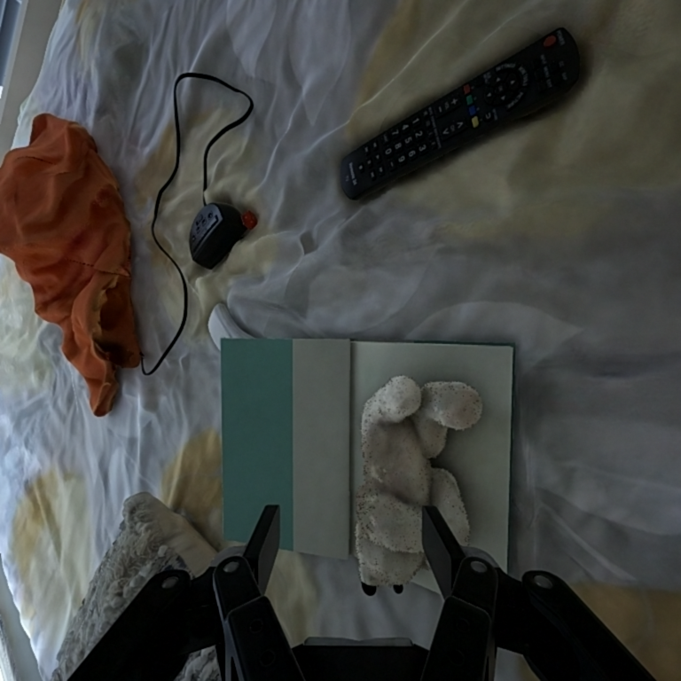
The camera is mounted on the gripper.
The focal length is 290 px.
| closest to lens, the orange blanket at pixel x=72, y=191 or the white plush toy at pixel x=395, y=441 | white plush toy |
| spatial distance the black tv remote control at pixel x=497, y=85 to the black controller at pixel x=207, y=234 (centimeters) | 36.5 |
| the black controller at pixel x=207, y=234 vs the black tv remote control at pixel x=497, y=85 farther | black controller |
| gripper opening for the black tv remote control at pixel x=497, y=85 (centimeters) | 5.0 |
